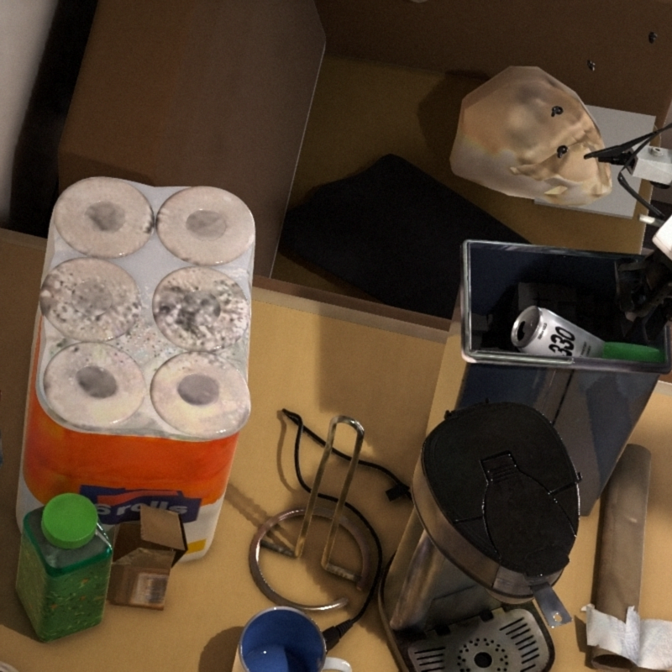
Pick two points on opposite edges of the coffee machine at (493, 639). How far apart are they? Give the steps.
Real size ≈ 14.2 cm
Opposite edges: (418, 639), (545, 639)
Size in pixels = 545 - 418 = 127 px
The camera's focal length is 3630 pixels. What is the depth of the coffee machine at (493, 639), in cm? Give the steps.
Distance = focal length * real size / size in pixels = 3630 * 14.2 / 127 = 405.9 cm
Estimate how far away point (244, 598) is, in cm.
401.1
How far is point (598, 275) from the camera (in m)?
3.94
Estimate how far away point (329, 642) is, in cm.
397.8
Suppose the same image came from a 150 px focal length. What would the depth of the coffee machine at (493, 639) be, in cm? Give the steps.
Distance = focal length * real size / size in pixels = 150 * 14.2 / 127 = 16.8 cm
